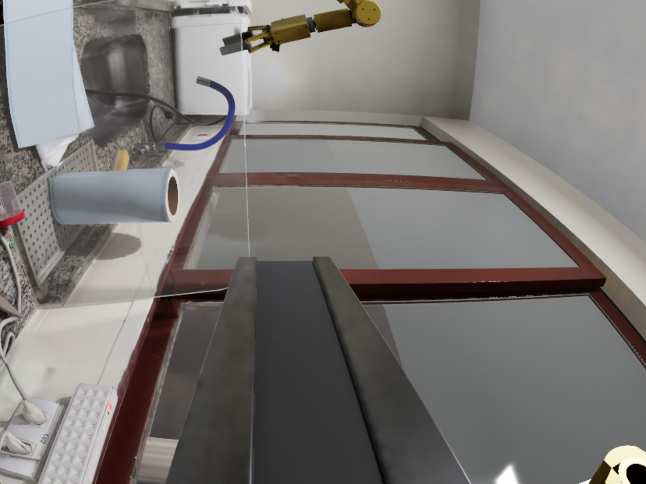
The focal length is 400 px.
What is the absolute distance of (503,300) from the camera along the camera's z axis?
0.82m

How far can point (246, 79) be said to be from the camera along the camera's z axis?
1.62 meters

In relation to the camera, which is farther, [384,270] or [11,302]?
[384,270]

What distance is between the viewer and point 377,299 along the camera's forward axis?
2.579 feet

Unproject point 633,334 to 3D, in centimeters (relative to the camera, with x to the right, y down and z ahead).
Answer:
(71.7, 19.8, 71.4)

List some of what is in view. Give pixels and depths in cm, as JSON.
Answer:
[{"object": "clear acrylic sheet", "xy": [157, 210], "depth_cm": 56.7}, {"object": "white emergency light", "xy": [72, 477], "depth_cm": 31.4}, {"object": "white power cord", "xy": [30, 408], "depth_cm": 36.7}]

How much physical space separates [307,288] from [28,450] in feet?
1.59

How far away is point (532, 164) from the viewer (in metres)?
1.55

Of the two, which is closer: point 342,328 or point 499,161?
point 342,328

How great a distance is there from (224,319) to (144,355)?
0.63 m

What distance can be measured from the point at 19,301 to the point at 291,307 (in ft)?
2.16

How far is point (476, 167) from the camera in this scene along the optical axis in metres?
1.47

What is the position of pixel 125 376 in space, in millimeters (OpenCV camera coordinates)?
(-269, 188, 486)

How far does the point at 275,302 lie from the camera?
74 mm

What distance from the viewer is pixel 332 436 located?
0.04 meters

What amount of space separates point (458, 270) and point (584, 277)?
350 mm

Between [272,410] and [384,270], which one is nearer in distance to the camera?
[272,410]

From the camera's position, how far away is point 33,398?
0.42 metres
